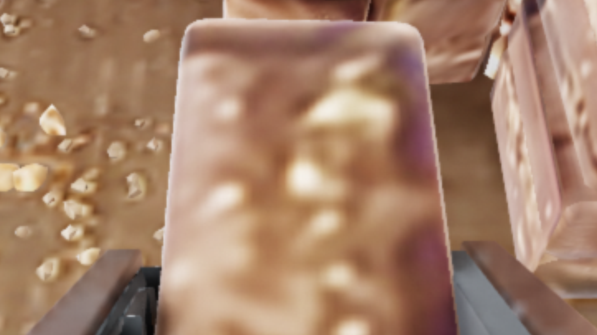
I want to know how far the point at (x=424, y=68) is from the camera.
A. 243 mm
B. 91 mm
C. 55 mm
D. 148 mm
B
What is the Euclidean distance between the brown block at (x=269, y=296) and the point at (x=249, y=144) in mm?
18 mm
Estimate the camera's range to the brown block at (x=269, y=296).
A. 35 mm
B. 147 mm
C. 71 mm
C
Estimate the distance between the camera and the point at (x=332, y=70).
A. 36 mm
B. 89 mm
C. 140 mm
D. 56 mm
B
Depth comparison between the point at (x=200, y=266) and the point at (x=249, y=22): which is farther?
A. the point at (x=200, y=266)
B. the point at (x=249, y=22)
B
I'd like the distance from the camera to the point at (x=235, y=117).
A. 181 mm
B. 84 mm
B
